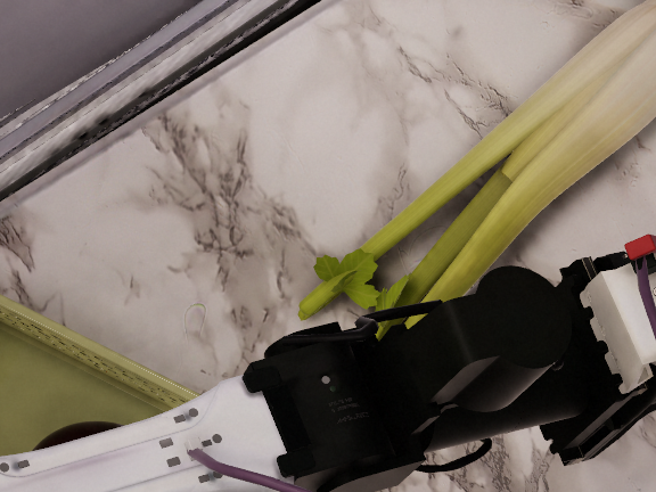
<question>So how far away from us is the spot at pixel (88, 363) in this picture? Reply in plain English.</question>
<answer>2.06 m or so.</answer>
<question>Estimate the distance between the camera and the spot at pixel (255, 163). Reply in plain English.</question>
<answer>2.08 m.</answer>
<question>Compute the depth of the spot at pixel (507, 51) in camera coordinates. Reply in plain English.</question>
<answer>The depth is 2.06 m.</answer>
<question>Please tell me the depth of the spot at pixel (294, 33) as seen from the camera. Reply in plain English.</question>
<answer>It's roughly 2.09 m from the lens.</answer>
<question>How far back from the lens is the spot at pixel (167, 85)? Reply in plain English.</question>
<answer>It's 2.14 m away.</answer>
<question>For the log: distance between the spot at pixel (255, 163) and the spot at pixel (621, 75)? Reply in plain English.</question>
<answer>0.24 m or so.</answer>
